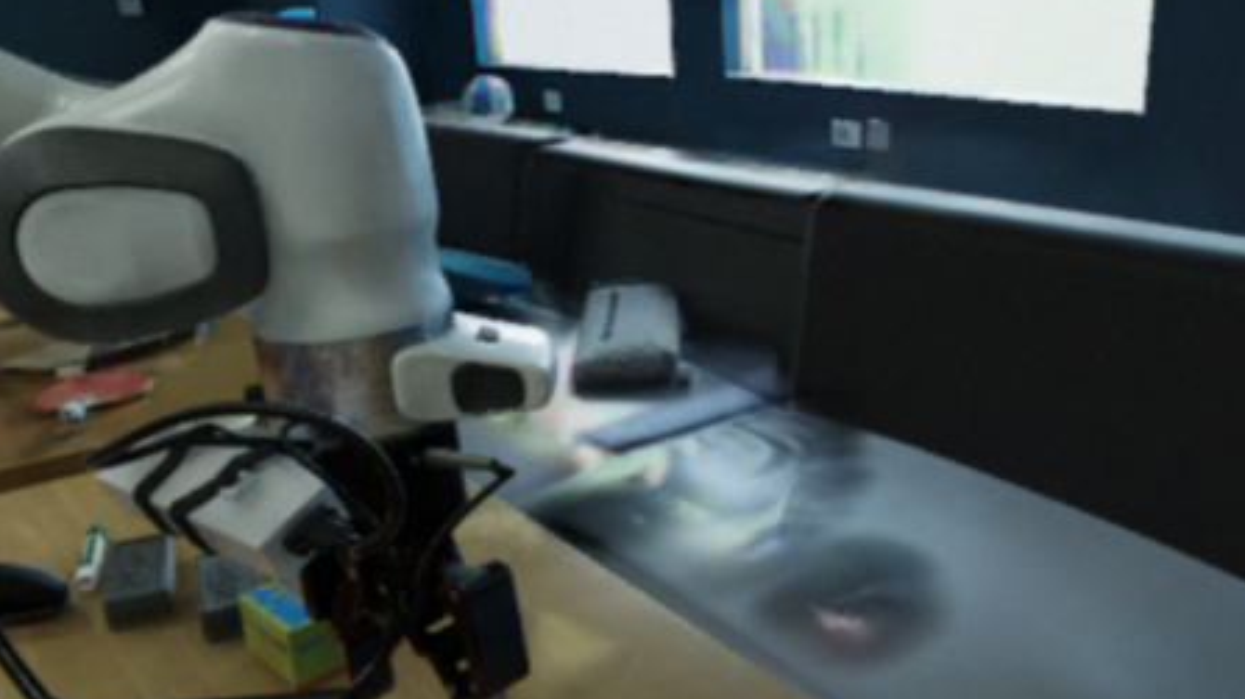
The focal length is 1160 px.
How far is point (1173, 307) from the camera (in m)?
1.68
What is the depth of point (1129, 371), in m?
1.75
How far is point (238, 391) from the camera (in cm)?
156.0
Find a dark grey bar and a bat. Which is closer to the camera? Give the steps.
Dark grey bar: pixel (132, 563), depth ~ 104.7 cm
Bat: pixel (84, 388), depth ~ 156.0 cm
Depths: 104.7 < 156.0
Closer to the camera: dark grey bar
